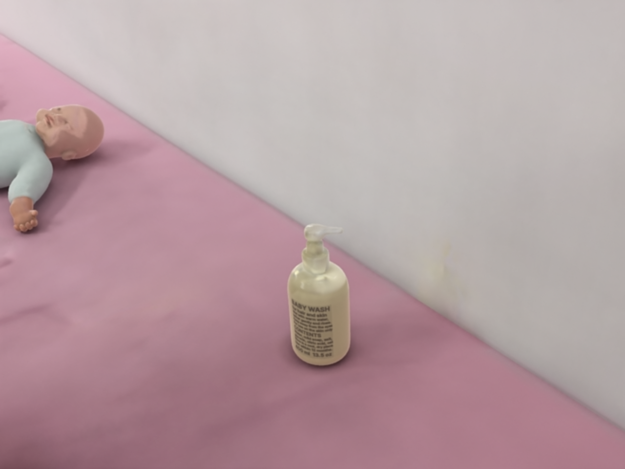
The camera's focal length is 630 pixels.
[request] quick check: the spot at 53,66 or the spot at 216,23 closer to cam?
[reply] spot at 216,23
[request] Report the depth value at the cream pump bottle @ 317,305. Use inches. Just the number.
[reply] 27.4
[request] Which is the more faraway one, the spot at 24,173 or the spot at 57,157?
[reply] spot at 57,157
